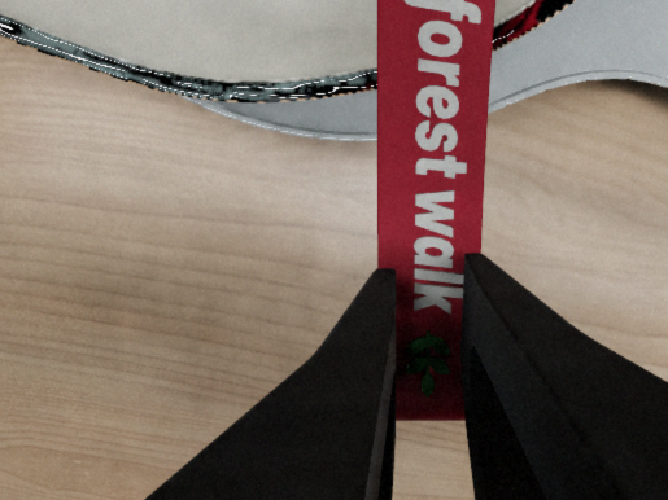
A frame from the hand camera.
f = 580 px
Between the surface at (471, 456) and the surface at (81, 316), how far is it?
6.4 in

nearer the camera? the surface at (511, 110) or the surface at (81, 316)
The surface at (511, 110)

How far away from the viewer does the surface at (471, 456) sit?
3.2 in

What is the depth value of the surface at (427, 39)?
3.0 in

